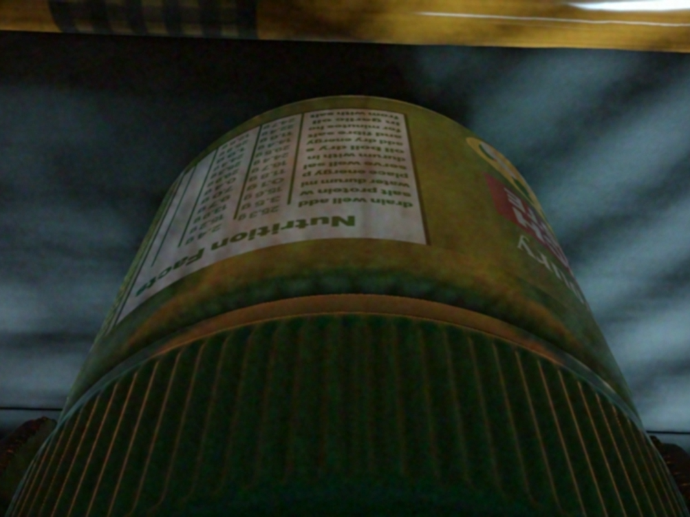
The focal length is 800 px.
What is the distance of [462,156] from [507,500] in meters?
0.061

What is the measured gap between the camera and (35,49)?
140mm

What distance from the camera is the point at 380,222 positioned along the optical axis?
0.079 metres

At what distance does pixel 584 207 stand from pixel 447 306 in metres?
0.091

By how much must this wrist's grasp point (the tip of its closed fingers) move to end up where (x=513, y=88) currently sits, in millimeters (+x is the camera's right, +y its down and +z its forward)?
(29, -56, 43)

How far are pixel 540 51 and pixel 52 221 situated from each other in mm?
96

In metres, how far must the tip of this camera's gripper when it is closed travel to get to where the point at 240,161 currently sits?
0.041

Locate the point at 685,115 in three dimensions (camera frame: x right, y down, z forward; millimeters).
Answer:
(61, -26, 141)

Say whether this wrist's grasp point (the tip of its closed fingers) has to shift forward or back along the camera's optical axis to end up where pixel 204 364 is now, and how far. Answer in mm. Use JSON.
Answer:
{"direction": "back", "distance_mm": 35}

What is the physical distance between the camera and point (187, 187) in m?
0.106

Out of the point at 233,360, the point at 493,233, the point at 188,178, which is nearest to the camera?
the point at 233,360

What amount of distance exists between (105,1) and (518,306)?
82 millimetres

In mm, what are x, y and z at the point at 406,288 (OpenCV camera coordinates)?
(5, 3, 71)

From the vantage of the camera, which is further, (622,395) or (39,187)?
(39,187)

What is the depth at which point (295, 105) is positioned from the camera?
0.373ft

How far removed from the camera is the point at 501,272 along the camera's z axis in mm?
77

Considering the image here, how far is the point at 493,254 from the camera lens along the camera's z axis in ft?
0.261

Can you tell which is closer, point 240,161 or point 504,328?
point 504,328

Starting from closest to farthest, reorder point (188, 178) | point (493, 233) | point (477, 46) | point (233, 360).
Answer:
point (233, 360)
point (493, 233)
point (188, 178)
point (477, 46)

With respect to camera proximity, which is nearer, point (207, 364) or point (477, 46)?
point (207, 364)

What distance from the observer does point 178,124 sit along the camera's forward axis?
145 mm

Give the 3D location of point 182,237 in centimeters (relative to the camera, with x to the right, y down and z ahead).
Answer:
(-1.8, -0.2, 8.9)

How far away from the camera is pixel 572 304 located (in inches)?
3.27

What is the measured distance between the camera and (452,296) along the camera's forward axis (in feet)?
0.234

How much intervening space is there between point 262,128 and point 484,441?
0.066 metres

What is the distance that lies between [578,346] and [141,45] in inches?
3.80

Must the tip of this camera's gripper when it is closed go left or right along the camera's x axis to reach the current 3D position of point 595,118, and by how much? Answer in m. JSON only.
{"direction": "right", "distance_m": 0.044}
